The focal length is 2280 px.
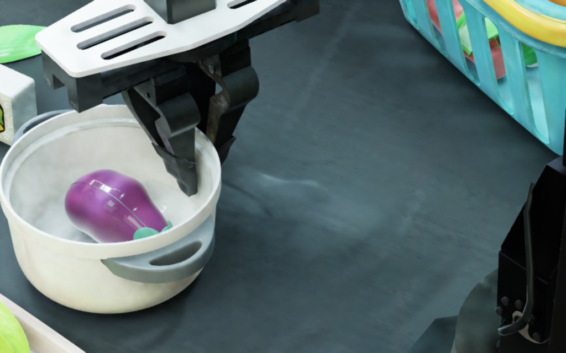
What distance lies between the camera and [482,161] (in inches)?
51.11

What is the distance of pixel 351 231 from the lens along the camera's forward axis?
1.252 m

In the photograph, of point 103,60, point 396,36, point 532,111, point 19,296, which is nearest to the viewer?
point 103,60

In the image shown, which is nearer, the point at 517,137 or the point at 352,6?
the point at 517,137

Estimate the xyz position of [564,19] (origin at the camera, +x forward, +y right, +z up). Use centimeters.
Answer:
(118.9, 14.7, 8.2)

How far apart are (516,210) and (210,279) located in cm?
17.8

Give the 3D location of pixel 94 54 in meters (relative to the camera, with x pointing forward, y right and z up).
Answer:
(1.134, -0.094, 0.061)

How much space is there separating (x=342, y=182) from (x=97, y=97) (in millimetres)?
196

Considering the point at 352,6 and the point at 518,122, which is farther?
the point at 352,6

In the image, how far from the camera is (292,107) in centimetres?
133.4

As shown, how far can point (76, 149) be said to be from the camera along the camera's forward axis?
1.241m

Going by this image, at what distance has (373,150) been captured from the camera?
4.281 feet

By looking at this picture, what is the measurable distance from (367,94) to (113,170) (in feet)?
0.625

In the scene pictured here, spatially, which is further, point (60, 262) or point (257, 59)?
point (257, 59)

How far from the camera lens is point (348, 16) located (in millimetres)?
1402

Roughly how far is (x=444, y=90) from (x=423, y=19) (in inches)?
1.83

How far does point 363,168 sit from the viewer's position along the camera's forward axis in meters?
1.292

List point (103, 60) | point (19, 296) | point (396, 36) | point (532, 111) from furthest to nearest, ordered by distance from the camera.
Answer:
point (396, 36) > point (532, 111) > point (19, 296) > point (103, 60)

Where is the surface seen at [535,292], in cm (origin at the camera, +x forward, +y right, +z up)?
(93.8, 10.4, -4.8)

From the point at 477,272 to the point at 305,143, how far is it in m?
0.142

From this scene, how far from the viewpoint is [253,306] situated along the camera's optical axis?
1206 millimetres

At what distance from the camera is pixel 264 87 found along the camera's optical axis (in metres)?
1.348

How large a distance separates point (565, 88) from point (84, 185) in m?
0.266
